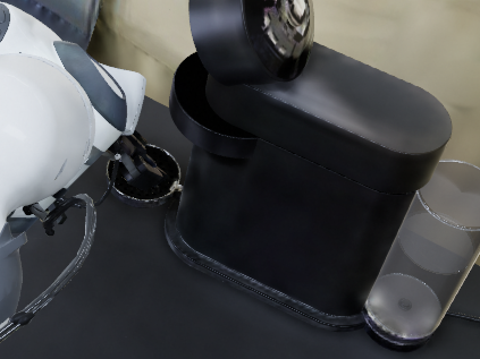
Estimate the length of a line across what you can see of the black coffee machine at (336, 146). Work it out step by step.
Actual size ~ 26.4 cm
Opposite edges: (182, 134), (442, 155)
Apparent size = sqrt((442 - 182)**2 + (155 - 134)**2) = 261 px
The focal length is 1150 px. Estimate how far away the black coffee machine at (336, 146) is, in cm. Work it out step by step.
Depth = focal length * actual size / apparent size = 1150 * 26.4 / 261 = 116.3 cm
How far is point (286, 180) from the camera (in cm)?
119.5
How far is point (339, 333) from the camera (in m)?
1.307
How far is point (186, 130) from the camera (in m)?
1.197
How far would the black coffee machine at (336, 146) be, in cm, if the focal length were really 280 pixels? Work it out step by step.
Depth = focal length * actual size / apparent size = 280 * 26.4 / 261 = 28.3 cm
